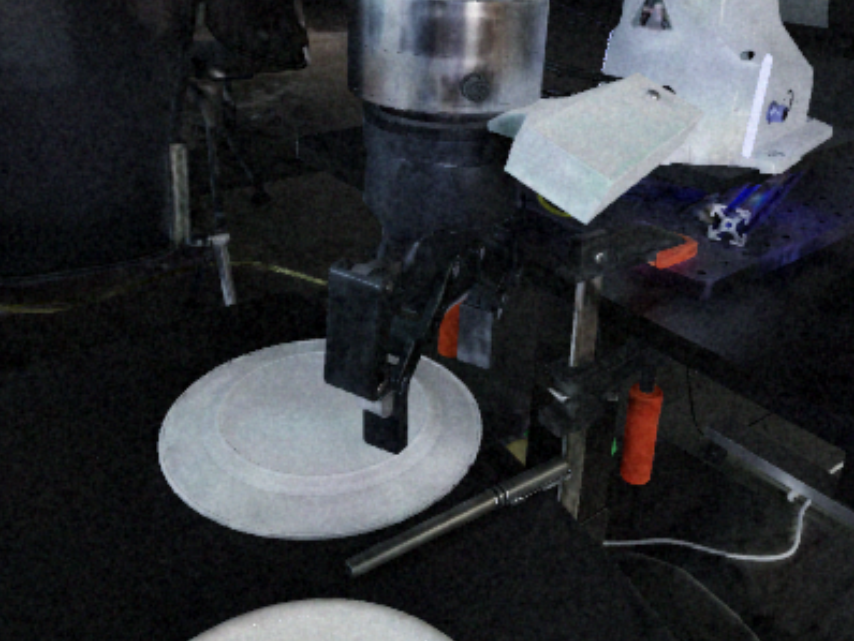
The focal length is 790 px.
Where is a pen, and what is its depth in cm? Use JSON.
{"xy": [479, 502], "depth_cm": 40.8}
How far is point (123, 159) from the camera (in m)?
1.346
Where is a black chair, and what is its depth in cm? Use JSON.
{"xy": [11, 181], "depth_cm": 127.7}
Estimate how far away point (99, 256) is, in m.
1.403
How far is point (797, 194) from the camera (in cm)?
63.7
